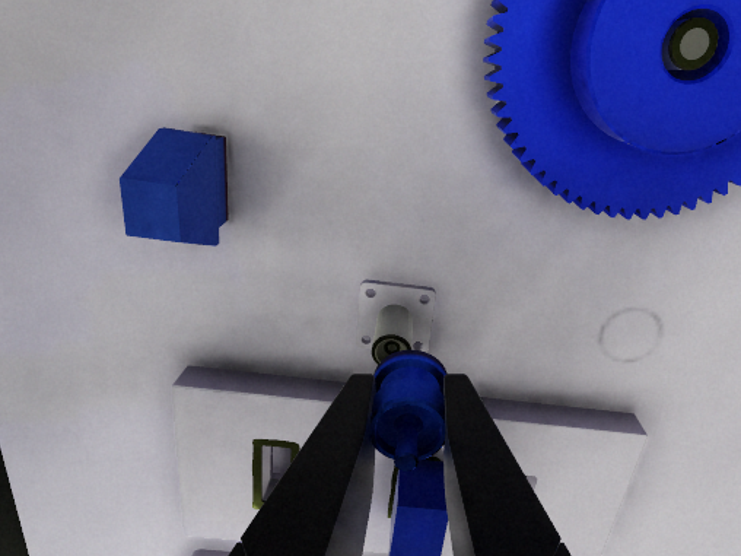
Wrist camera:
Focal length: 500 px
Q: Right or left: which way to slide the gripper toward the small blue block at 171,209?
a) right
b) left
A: b) left
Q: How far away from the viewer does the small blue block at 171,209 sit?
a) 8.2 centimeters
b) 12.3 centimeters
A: a) 8.2 centimeters
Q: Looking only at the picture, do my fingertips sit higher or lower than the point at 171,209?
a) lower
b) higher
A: a) lower
